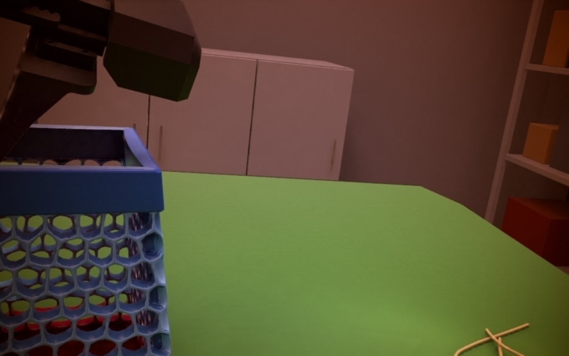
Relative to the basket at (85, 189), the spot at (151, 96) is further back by 6.0 feet.
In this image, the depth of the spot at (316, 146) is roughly 7.3 feet.
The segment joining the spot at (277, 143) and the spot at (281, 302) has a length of 5.8 feet.
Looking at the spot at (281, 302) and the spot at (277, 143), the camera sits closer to the spot at (281, 302).
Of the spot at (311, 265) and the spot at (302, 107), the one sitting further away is the spot at (302, 107).
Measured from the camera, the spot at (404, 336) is 1.3 feet away.
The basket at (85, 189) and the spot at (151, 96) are 6.2 feet apart.
